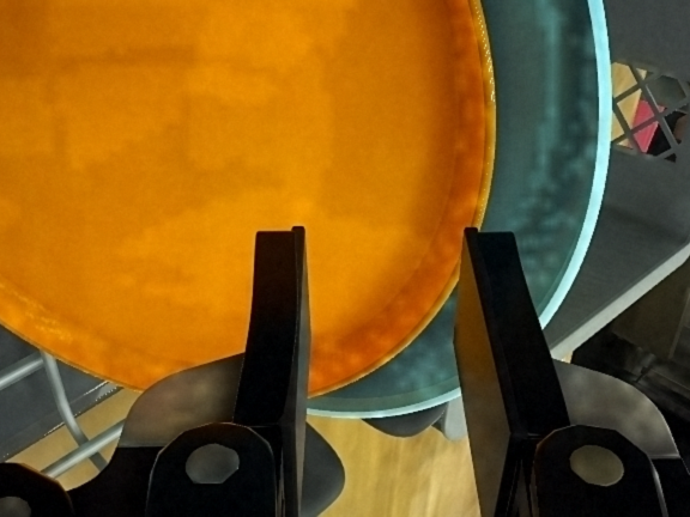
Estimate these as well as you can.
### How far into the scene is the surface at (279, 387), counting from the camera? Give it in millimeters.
89 millimeters

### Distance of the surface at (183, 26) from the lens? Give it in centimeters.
16.7 centimeters

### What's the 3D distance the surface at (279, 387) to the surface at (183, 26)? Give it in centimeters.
10.2 centimeters

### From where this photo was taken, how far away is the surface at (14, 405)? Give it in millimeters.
317 millimeters

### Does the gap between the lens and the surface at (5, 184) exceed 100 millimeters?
yes

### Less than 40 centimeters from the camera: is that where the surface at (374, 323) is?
yes

